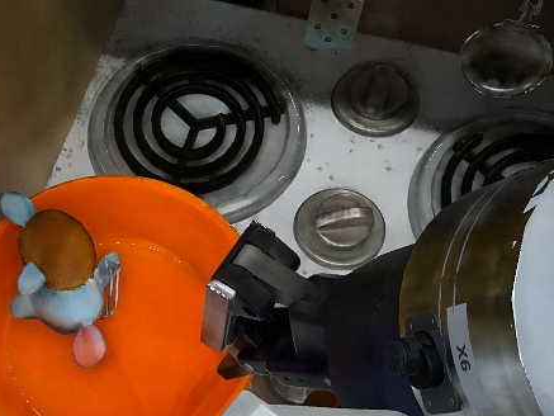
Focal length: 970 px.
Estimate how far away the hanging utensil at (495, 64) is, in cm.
50.7
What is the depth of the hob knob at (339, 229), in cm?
60.2
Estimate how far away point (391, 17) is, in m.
0.61
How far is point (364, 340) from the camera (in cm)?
28.4
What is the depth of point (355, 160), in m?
0.59
